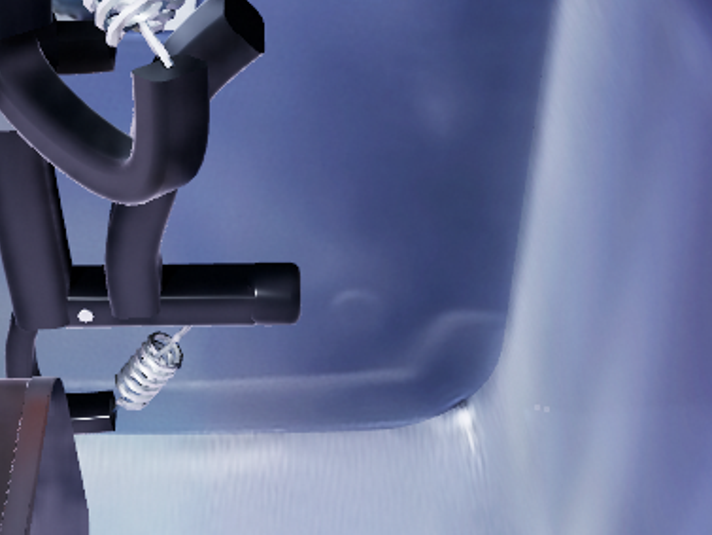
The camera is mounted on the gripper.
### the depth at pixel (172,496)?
42.7 centimeters

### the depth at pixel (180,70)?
22.6 centimeters

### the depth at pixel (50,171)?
36.2 centimeters

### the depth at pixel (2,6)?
24.6 centimeters

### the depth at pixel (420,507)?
42.4 centimeters

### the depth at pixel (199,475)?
43.3 centimeters

